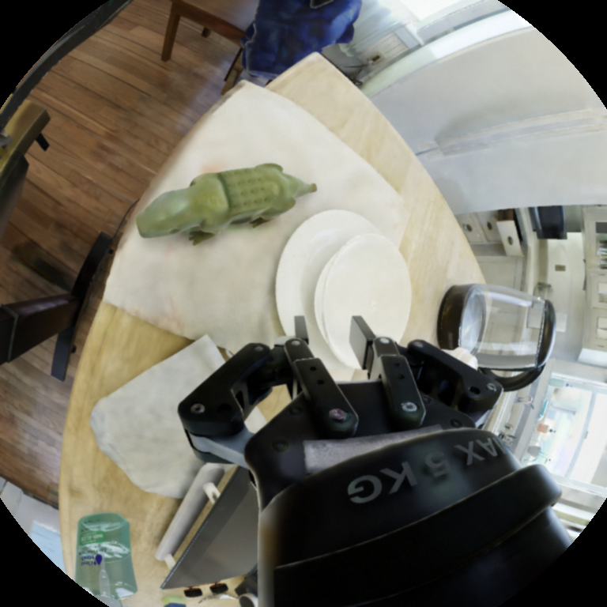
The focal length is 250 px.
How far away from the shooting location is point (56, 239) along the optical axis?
649 mm

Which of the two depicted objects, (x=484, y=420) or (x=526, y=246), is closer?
(x=484, y=420)

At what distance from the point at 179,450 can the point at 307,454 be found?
20.5 centimetres

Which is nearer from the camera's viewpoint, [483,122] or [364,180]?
[364,180]

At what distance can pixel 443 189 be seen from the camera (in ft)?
4.023

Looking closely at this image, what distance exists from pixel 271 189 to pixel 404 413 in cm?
16.1

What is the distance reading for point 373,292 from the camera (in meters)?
0.292

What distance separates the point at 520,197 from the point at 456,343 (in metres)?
1.262

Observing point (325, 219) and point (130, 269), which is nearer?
point (130, 269)

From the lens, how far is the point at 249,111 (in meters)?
0.196

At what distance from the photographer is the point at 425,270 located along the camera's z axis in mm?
373

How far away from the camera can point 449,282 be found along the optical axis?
42.6 centimetres

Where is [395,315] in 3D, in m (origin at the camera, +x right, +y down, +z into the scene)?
(0.110, 0.015, 0.283)

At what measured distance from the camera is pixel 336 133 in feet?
0.843

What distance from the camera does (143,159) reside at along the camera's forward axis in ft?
2.664

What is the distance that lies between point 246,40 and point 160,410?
1204 millimetres

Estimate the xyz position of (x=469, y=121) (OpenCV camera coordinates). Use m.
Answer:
(0.759, -0.835, 0.738)

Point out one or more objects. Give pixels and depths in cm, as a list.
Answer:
- glass kettle (524,342): 26.7 cm
- green bottle (127,523): 14.9 cm
